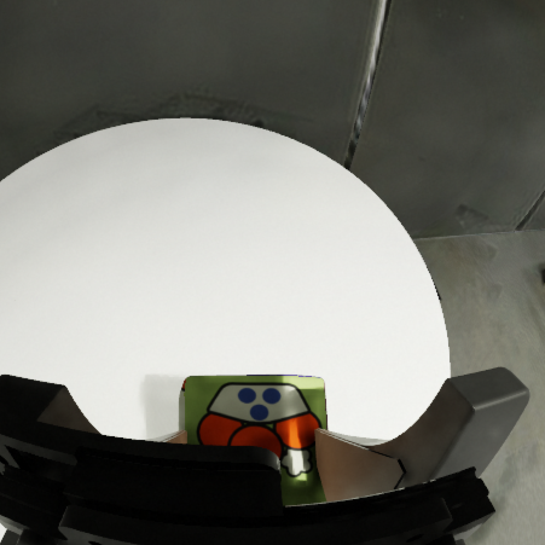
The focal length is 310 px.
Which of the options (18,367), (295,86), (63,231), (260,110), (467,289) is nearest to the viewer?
(18,367)

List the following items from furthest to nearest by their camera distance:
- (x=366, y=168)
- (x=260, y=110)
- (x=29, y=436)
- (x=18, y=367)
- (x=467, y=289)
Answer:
(x=467, y=289) > (x=366, y=168) > (x=260, y=110) > (x=18, y=367) > (x=29, y=436)

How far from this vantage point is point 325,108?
82.2 cm

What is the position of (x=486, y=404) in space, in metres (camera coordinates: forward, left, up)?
(0.045, -0.041, -0.024)

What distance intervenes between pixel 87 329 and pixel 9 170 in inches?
33.28

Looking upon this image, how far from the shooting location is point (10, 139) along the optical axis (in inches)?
25.28

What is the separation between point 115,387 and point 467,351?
1.395m

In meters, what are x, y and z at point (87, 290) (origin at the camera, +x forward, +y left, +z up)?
(0.385, 0.262, -0.027)

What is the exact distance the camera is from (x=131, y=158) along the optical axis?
0.566 meters

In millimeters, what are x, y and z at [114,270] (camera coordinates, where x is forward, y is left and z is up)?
(410, 230, 3)

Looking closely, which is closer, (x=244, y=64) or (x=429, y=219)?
(x=244, y=64)

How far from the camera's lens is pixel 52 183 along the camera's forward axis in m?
0.514

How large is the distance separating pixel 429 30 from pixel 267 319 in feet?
3.033

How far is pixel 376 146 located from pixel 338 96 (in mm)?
261

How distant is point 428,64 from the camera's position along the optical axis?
0.724m

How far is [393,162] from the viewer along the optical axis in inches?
41.43

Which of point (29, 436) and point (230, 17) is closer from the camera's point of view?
point (29, 436)

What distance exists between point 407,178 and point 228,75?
802 millimetres

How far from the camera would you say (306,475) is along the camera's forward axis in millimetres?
131

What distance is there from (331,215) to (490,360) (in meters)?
1.237

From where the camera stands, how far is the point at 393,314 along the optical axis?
16.21 inches

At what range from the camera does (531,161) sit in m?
1.143

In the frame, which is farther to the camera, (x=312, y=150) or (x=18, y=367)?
(x=312, y=150)
